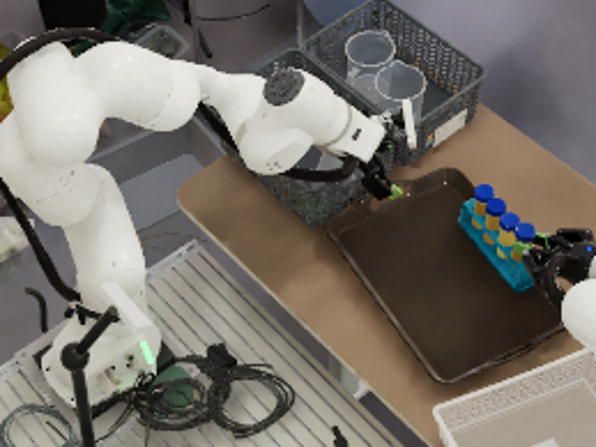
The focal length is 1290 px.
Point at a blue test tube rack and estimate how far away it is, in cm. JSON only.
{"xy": [518, 273], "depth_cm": 220.6}
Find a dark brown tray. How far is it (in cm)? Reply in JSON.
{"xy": [470, 307], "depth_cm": 222.6}
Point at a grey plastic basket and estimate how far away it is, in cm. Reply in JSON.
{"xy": [442, 123], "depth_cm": 243.8}
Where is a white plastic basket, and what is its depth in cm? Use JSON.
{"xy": [546, 429], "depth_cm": 205.8}
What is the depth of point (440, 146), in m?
2.48
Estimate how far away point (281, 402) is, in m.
2.27
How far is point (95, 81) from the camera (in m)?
1.86
